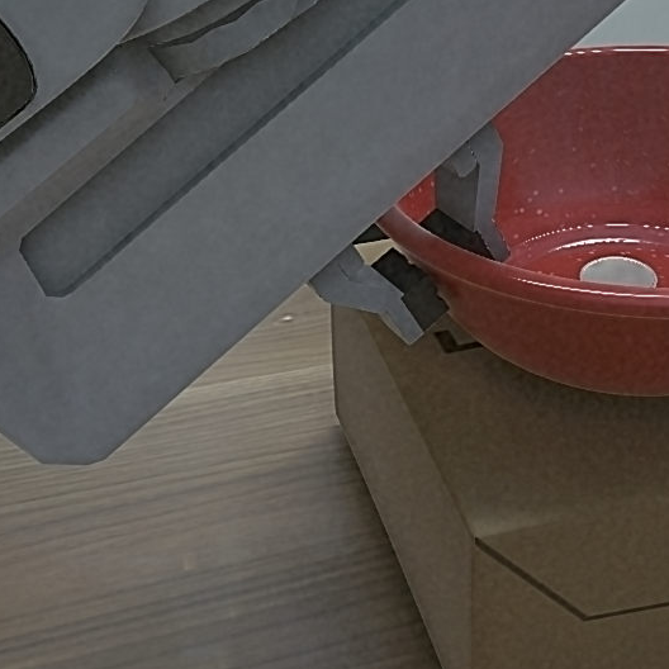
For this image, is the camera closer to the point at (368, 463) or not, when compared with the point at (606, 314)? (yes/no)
No.

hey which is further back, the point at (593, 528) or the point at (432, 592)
The point at (432, 592) is further.

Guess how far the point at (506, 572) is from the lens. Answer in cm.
The point at (506, 572) sits about 23.9 cm away.

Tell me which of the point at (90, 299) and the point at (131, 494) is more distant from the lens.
The point at (131, 494) lies farther out.

